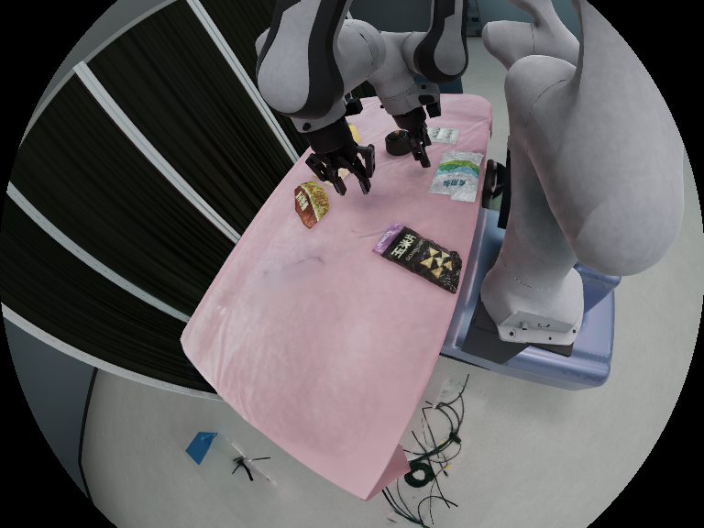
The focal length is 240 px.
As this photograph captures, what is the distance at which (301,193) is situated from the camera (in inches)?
28.82

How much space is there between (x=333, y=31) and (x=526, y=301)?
392 mm

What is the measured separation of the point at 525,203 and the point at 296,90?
25.8cm

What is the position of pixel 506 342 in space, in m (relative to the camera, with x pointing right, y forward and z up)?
(0.324, 0.421, -0.164)

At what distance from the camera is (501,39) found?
0.991 ft

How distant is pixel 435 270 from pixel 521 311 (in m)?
0.189

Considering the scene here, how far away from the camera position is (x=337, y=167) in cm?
42.5

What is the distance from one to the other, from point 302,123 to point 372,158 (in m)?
0.139

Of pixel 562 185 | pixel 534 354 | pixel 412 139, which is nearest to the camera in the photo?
pixel 562 185

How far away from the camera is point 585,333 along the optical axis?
1.718 ft

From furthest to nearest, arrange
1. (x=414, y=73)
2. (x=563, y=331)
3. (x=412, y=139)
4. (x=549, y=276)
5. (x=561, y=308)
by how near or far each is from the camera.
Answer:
1. (x=412, y=139)
2. (x=414, y=73)
3. (x=563, y=331)
4. (x=561, y=308)
5. (x=549, y=276)

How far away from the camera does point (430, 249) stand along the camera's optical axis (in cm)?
46.6

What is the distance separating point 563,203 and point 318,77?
0.700ft

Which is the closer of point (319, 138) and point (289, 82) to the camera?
point (289, 82)

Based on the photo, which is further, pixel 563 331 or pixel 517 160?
pixel 563 331

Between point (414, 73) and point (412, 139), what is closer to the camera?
point (414, 73)

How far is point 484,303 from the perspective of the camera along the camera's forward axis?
0.396 metres

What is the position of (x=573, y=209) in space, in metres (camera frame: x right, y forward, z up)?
(0.128, 0.097, 0.032)

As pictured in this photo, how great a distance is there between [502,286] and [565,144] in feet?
0.872

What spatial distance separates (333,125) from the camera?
0.332 metres

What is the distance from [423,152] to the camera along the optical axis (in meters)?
0.495

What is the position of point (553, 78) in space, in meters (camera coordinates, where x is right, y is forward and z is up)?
(0.157, 0.102, 0.145)

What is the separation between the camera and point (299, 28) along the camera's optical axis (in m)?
0.129
